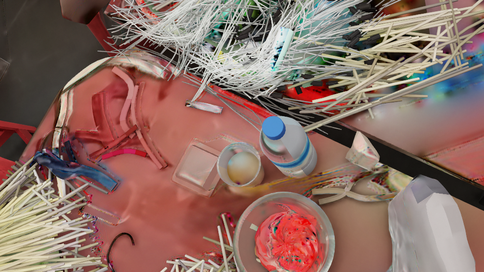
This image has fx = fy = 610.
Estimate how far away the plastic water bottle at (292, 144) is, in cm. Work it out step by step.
Actual span ≈ 6.4 cm
Edges: (271, 161), (306, 134)
Apparent span = √((306 − 271)² + (161 − 134)²) = 44 px
Distance = focal length × actual span ÷ apparent span = 610 × 6.4 ÷ 44 = 88.7 cm
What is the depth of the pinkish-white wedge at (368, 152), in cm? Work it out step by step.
Actual span ≈ 4.6 cm
Edges: (352, 145), (379, 158)
Apparent span = √((379 − 352)² + (158 − 145)²) = 30 px
Distance = focal length × actual span ÷ apparent span = 610 × 4.6 ÷ 30 = 93.5 cm
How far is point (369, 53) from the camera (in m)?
0.988
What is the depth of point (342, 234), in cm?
97.3
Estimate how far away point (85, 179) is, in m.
1.107
